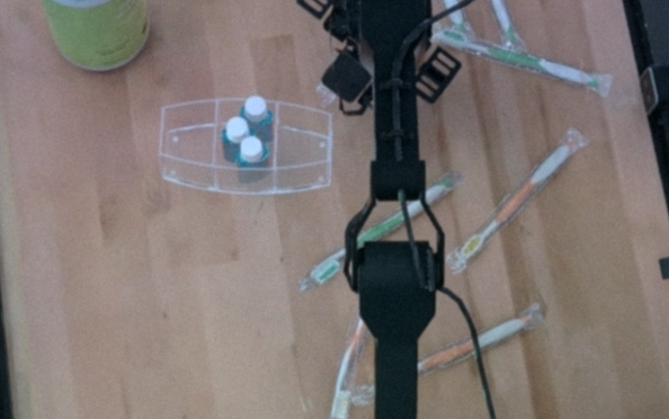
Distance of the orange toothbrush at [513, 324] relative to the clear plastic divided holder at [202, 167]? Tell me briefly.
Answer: Straight line: 0.36 m.
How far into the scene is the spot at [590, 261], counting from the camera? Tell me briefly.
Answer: About 1.97 m from the camera.
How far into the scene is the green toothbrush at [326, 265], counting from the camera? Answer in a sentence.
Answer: The camera is 1.95 m from the green toothbrush at [326, 265].
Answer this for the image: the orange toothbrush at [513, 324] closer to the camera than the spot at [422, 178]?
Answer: no
